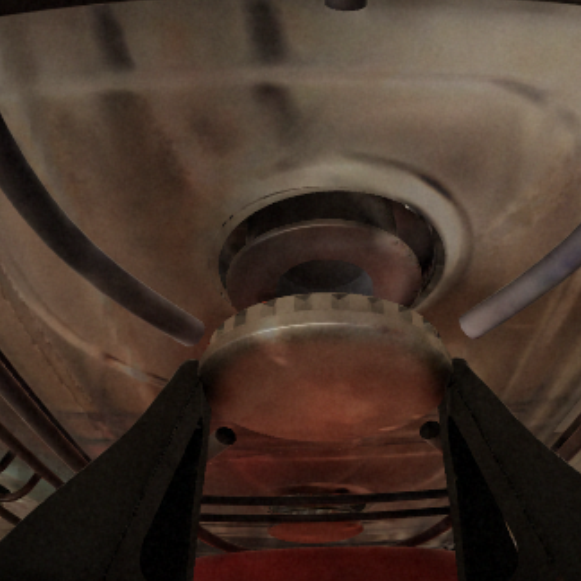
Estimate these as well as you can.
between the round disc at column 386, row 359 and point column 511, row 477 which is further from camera the round disc at column 386, row 359
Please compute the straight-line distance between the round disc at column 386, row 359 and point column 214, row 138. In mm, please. around 60 mm
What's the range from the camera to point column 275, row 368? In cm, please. around 11.9 cm
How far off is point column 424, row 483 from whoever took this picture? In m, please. around 0.321 m
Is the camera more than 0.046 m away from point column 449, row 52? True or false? true
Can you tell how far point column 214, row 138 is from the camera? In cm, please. around 12.6 cm
